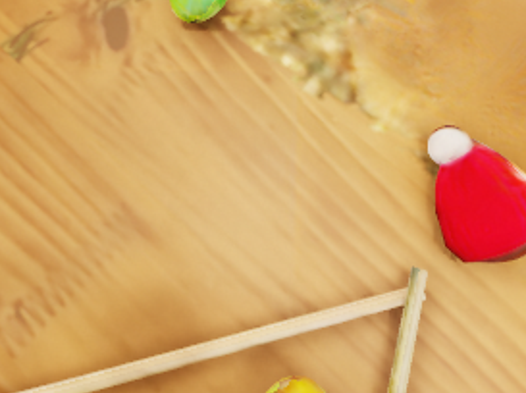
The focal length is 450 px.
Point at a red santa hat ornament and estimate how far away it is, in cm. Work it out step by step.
Location: (480, 214)
Edges: (481, 142), (496, 261)
Apparent span = √((496 - 481)² + (261 - 142)²) = 120 px
Real span ≈ 4.2 cm
Depth = focal length × real span / apparent span = 450 × 4.2 / 120 = 15.8 cm
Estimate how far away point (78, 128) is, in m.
0.182
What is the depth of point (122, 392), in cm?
15.1
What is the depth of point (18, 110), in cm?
18.4
